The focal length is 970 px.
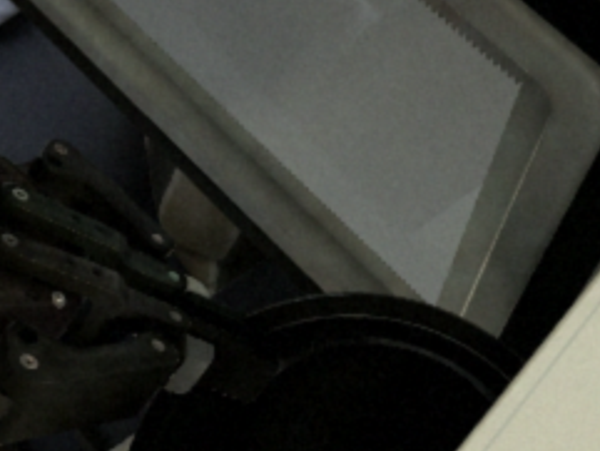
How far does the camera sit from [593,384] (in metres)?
0.19

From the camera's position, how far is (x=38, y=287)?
0.991 feet

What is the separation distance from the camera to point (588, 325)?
0.20m

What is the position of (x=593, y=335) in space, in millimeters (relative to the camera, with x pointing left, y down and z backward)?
(-62, 23, -197)

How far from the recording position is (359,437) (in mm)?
400

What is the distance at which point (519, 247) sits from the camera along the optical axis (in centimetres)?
34.7

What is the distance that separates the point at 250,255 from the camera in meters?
1.02

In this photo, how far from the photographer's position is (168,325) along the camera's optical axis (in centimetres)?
32.2

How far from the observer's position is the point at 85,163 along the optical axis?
14.45 inches

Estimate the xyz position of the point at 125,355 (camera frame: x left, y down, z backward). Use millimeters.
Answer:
(52, 39, -297)

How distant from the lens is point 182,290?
343mm
